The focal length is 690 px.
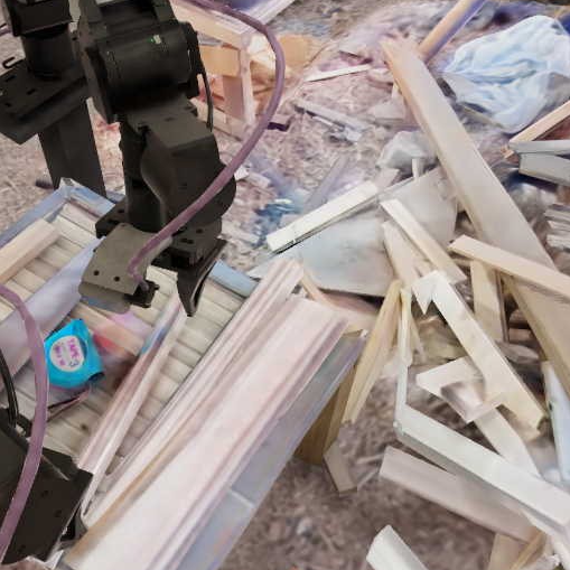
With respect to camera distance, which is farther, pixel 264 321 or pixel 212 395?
pixel 264 321

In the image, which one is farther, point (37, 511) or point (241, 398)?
point (241, 398)

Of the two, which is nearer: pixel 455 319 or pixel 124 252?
pixel 124 252

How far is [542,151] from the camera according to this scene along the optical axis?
1159mm

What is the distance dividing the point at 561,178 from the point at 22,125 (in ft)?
2.651

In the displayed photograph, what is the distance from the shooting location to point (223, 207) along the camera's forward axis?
0.535 metres

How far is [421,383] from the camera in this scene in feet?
3.099

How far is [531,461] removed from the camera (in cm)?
80.3

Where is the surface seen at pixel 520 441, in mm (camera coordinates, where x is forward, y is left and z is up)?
(834, -283, -189)

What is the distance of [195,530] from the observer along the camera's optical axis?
1.916ft

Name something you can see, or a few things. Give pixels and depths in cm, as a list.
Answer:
- flat grey panel [365,264]: 117.5 cm
- pinkish wood strip [123,411]: 64.9 cm
- light wooden board [25,248]: 74.9 cm
- blue tape measure [72,342]: 65.8 cm
- white block [279,244]: 123.8 cm

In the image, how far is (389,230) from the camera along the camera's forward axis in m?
1.194

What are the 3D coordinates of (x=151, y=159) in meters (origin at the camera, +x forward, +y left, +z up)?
(0.527, 0.102, 0.096)

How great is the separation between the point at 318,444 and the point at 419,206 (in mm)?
517

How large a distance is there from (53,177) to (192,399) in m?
0.557

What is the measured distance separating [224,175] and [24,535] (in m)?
0.246

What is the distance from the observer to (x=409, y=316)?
3.396ft

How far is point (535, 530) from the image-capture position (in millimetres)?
776
